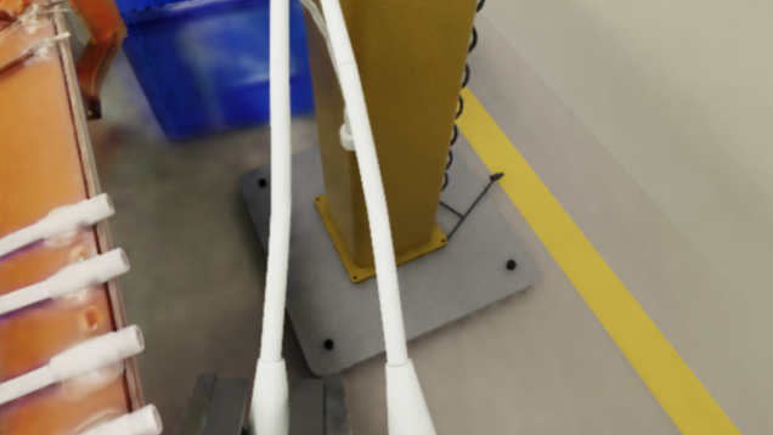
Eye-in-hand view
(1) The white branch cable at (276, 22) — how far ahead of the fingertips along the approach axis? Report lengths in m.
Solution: 0.035 meters
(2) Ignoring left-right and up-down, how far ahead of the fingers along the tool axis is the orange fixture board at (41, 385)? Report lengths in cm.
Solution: 9.0 centimeters
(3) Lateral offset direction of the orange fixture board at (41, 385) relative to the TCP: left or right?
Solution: Left
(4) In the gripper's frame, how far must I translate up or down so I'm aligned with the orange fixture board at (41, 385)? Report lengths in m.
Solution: 0.065 meters down
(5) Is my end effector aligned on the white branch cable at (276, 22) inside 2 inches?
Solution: No
